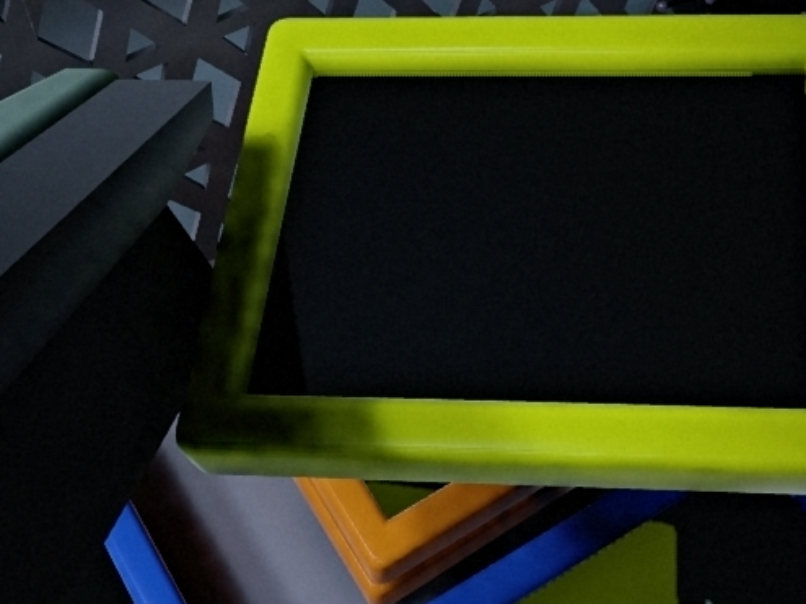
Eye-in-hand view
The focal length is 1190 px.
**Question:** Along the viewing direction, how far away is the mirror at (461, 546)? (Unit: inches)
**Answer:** 5.6 inches.

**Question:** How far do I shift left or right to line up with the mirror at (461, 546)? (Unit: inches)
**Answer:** 0.4 inches left.

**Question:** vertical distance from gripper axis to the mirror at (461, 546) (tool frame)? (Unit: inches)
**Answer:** 2.1 inches down.

